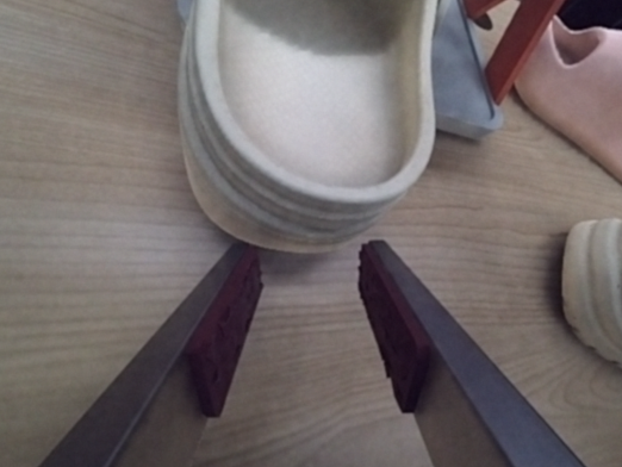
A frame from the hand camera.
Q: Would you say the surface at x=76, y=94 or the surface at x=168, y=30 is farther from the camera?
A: surface at x=168, y=30
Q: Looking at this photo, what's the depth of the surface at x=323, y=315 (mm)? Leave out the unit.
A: 110
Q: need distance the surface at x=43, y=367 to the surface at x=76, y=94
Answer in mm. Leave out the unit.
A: 115
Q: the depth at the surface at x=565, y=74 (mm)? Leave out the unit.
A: 216
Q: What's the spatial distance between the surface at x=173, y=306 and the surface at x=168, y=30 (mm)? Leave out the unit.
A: 154
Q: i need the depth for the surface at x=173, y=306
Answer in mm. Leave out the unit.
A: 93
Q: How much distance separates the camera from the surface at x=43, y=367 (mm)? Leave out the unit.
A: 76
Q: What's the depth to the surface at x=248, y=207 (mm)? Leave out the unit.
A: 65
